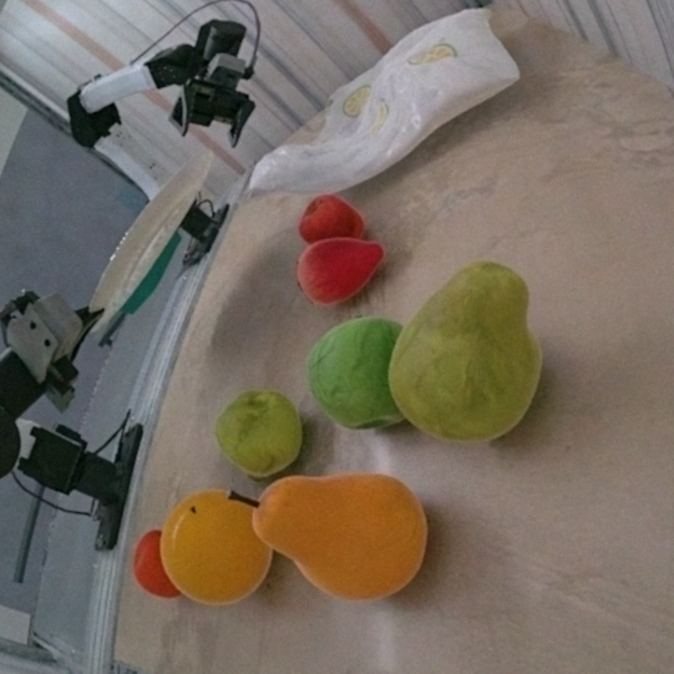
From where the picture was taken, the surface at column 95, row 128 is about 0.702 meters away.
From the viewpoint of this photo, the green pear located at column 470, row 378 is 0.171 meters away.
Looking at the orange pear located at column 355, row 551 and the white plastic bag located at column 457, row 64, what sits nearer the lens is the orange pear.
The camera sees the white plate located at column 192, row 177 at a depth of 0.420 meters.
In the real scene, the white plate located at column 192, row 177 and the white plastic bag located at column 457, row 64 are separated by 0.290 meters, point to point.
When the red strawberry located at column 330, row 269 and the yellow-green fruit located at column 253, row 424 are compared by camera distance, the farther is the red strawberry.
Judging by eye, the surface at column 216, row 185 is 1.218 meters from the camera.
The surface at column 277, row 10 lies at roughly 0.832 meters from the camera.
